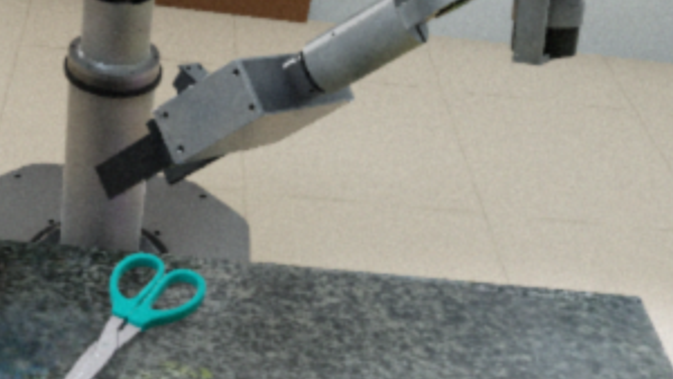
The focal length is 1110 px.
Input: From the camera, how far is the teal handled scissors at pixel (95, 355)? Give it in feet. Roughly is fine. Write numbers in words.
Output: Three feet
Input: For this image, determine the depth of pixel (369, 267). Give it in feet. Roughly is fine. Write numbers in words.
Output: Eight feet
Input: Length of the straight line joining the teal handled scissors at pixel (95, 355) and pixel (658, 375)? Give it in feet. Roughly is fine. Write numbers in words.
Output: Two feet
